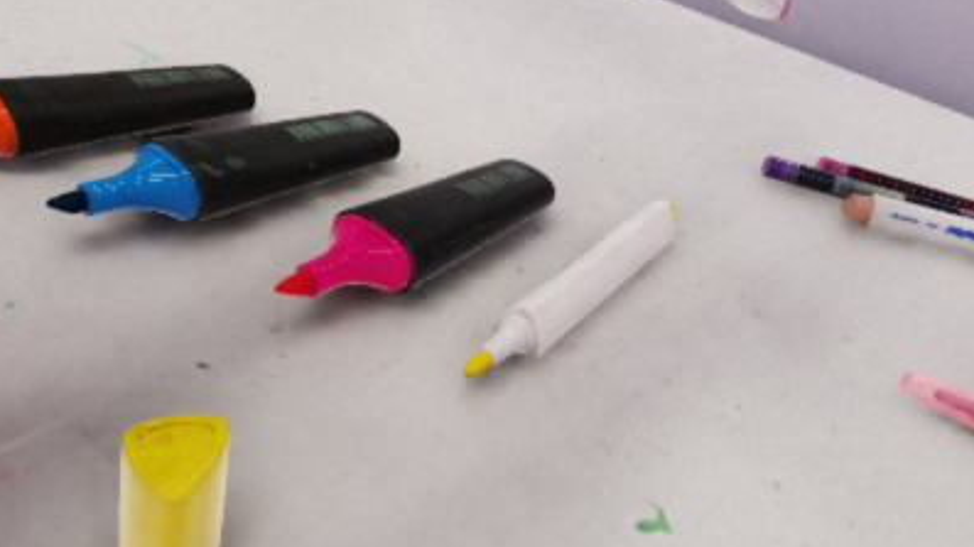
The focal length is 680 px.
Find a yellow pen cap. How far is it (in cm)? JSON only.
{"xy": [155, 496], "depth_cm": 8.0}
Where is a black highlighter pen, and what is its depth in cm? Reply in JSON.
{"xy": [79, 111], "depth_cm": 18.0}
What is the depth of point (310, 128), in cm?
20.0
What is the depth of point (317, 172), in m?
0.192
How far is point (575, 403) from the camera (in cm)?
15.1
